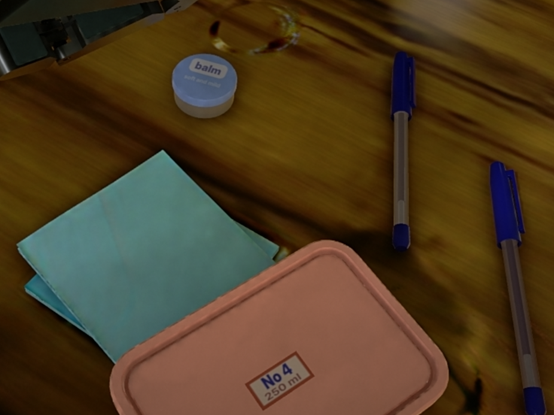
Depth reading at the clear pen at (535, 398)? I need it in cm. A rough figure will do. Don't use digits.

Thirty-two centimetres.

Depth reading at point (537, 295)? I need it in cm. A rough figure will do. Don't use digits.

Thirty-six centimetres.

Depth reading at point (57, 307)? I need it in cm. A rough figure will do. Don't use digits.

Thirty-two centimetres.

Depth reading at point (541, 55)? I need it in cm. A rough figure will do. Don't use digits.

Forty-seven centimetres.

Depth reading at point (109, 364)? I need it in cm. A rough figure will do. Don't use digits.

Thirty-two centimetres.

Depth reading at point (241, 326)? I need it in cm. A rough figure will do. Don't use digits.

Twenty-six centimetres.

